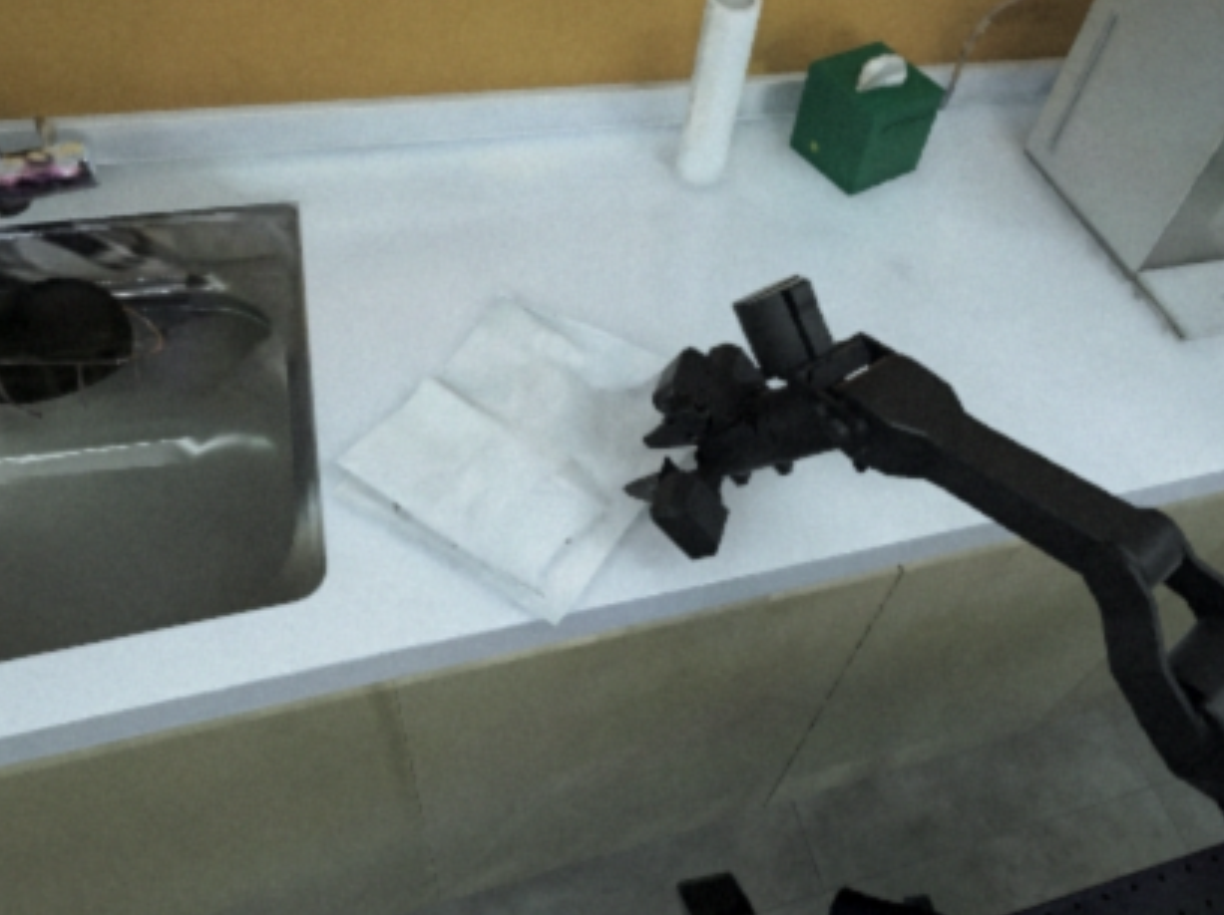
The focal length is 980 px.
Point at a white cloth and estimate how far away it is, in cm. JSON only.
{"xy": [552, 479], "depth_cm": 81.4}
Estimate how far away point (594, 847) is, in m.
1.330
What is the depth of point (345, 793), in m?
0.928
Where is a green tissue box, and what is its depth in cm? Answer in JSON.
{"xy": [866, 112], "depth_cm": 107.4}
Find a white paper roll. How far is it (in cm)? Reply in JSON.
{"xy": [734, 43], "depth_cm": 99.5}
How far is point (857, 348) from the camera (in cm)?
69.7
